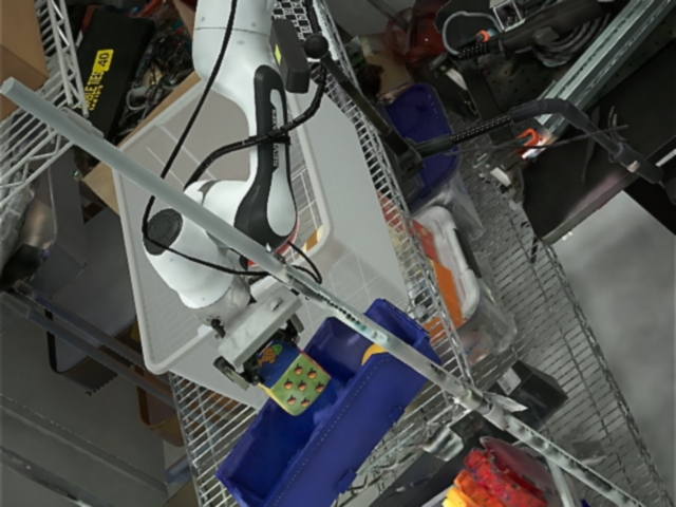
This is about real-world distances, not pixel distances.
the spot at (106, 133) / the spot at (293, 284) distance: 0.92 metres
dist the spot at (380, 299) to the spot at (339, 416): 0.22 metres
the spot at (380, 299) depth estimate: 2.96 metres
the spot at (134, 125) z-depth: 3.45 metres
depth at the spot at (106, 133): 3.42 metres
